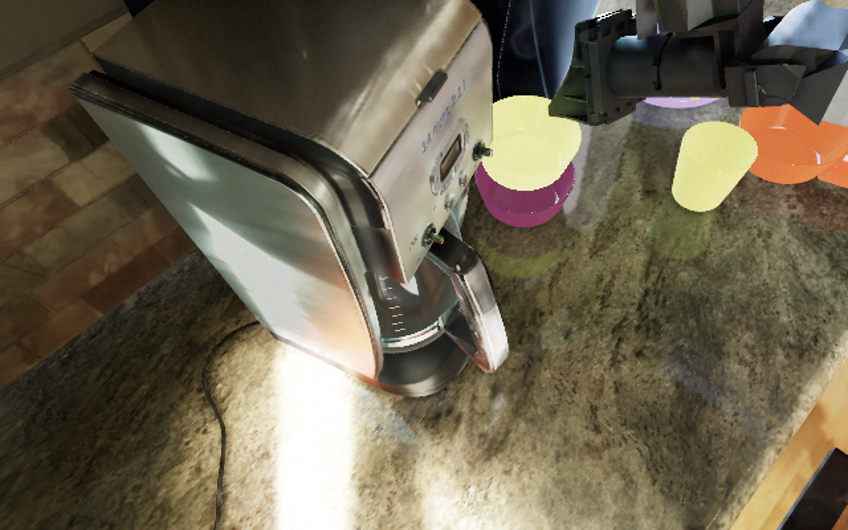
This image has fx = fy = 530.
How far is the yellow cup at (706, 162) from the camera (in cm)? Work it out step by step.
True size ≈ 7.5 cm
Edge pixels: (682, 143), (735, 185)
Size in the image = √((735 − 682)² + (185 − 143)²) = 68 px
Distance from the camera = focal length × true size ÷ size in the image = 530 × 7.5 ÷ 68 = 58.5 cm
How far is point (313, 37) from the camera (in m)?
0.32
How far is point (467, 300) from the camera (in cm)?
41.6
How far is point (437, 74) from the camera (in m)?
0.32
